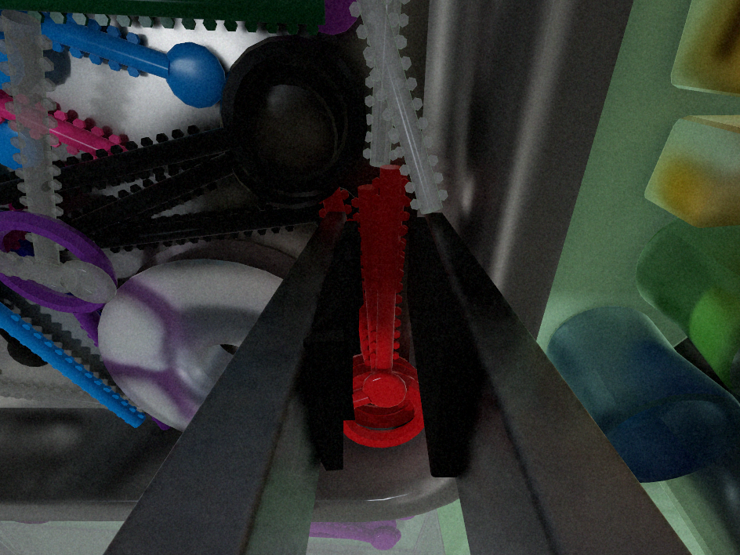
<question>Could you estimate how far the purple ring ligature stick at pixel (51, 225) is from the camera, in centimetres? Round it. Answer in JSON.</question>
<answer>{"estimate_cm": 8}</answer>
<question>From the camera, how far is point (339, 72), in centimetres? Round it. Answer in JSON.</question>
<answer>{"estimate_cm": 7}</answer>
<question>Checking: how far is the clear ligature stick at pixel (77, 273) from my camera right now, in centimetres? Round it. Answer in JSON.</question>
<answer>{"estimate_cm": 8}</answer>
